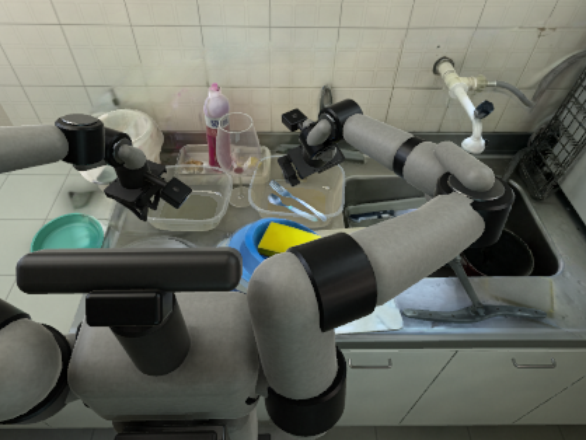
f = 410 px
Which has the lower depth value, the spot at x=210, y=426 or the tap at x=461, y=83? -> the spot at x=210, y=426
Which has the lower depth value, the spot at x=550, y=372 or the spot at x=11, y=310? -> the spot at x=11, y=310
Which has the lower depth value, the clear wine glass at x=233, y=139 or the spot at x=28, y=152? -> the spot at x=28, y=152
